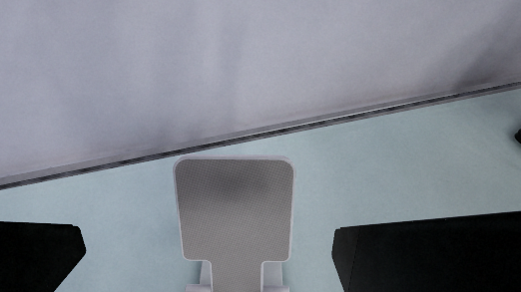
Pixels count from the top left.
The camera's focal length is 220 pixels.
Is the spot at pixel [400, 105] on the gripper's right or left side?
Right.

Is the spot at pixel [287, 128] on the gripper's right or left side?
Right.

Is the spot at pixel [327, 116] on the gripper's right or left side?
Right.

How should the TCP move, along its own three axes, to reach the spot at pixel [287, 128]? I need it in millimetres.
62 millimetres right, then 33 millimetres down, then 235 millimetres forward.

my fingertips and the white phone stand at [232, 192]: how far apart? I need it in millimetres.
About 45 millimetres.

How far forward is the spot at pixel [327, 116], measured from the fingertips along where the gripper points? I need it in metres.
About 0.252 metres.

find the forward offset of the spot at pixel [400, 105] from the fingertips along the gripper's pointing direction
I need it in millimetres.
About 271 millimetres.

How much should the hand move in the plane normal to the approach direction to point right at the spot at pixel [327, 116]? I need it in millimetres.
120 millimetres right, then 20 millimetres down.

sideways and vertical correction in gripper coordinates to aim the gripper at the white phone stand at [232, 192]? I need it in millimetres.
5 millimetres right, then 14 millimetres down.

